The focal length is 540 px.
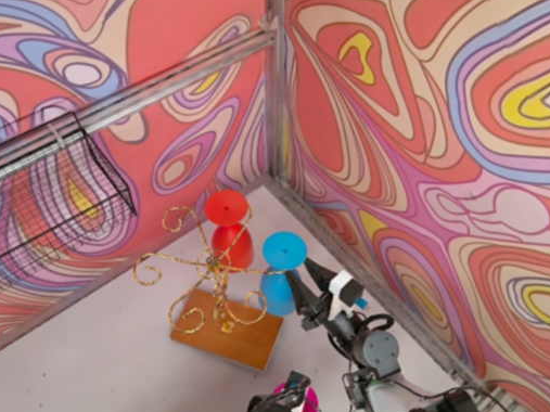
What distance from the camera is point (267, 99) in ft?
3.98

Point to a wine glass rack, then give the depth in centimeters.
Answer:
[248, 346], 112.6 centimeters

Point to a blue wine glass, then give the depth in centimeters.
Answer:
[289,248], 90.4 centimeters

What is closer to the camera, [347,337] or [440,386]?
[347,337]

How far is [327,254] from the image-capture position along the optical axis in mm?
1269

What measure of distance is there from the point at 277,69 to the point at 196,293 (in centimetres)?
51.4

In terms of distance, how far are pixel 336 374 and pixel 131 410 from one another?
41.3 centimetres

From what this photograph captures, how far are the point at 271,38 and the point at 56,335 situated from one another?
30.10 inches

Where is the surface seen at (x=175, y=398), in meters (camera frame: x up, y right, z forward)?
(-0.380, -0.195, 1.092)

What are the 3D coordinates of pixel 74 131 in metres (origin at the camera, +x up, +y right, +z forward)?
(0.123, -0.324, 0.889)

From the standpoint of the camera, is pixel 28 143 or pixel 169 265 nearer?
pixel 28 143

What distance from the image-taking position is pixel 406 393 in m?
0.76

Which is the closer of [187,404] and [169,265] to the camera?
[187,404]

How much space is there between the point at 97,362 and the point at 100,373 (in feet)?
0.08

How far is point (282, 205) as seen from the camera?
1349mm

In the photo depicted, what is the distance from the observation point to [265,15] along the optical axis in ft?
3.36

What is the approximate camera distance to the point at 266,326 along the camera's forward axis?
114.9 centimetres

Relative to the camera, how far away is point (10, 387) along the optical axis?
111.1 cm

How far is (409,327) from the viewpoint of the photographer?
1.18 m
